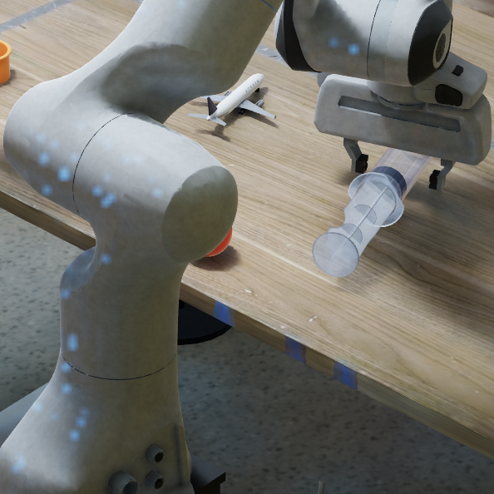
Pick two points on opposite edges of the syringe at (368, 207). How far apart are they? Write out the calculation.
Real size ~ 5.6 cm
Endpoints: (350, 196), (393, 223)
Size in the image = sqrt((393 - 350)**2 + (223 - 196)**2) = 51 px
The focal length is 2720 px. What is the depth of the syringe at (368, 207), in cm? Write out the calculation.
Distance from the camera = focal length * real size / size in the image = 2720 * 5.6 / 51 = 298.7 cm
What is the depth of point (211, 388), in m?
4.280
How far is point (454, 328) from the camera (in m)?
2.859
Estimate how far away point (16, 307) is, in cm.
447.3
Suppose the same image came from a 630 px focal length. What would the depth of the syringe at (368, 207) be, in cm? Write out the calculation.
Distance from the camera = focal length * real size / size in the image = 630 * 5.6 / 51 = 69.2 cm
